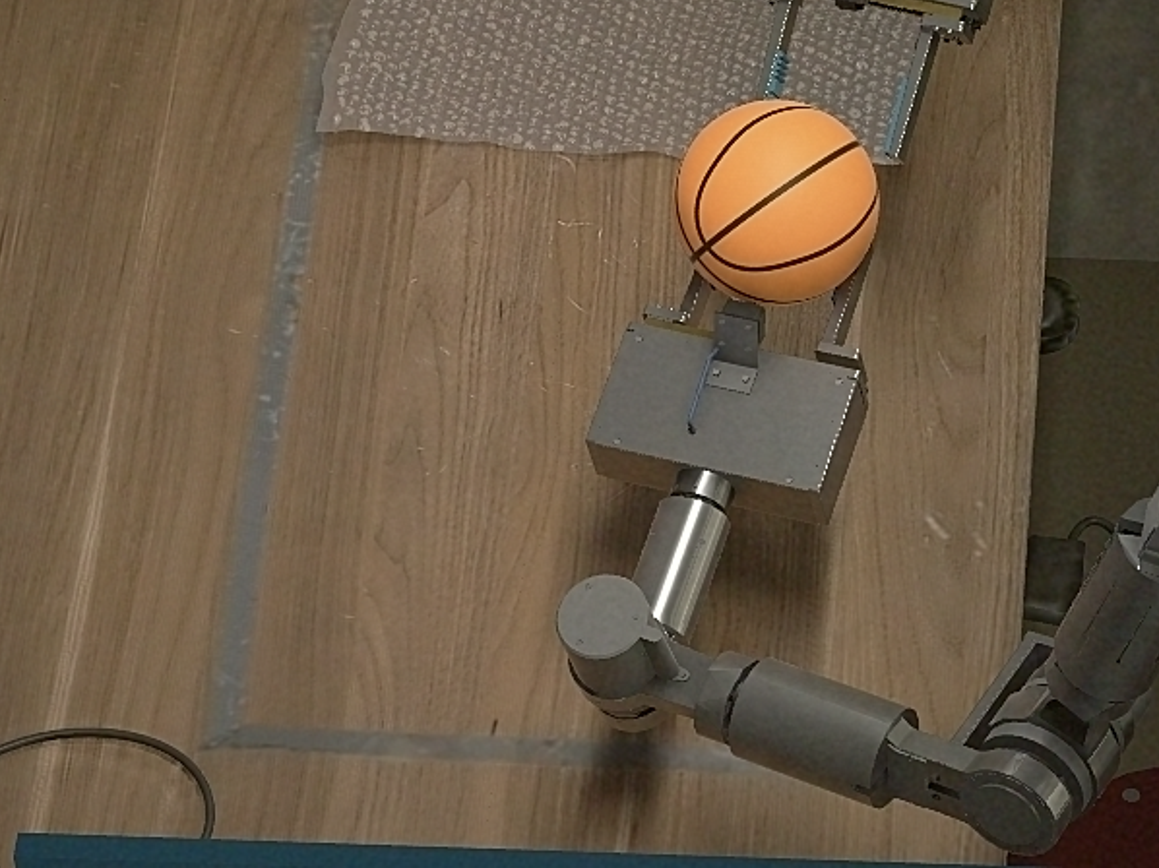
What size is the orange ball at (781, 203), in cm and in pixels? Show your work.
Real span ≈ 12.0 cm
Opposite edges: (672, 203), (879, 203)
Span in pixels = 879 − 672 = 207 px
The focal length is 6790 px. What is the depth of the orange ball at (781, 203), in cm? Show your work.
Depth = focal length × real span / span in pixels = 6790 × 12.0 / 207 = 393.6 cm
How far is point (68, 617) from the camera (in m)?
4.111
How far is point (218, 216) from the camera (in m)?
4.350
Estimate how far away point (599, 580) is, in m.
3.833
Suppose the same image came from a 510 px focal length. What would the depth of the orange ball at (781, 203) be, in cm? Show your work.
Depth = focal length × real span / span in pixels = 510 × 12.0 / 207 = 29.6 cm
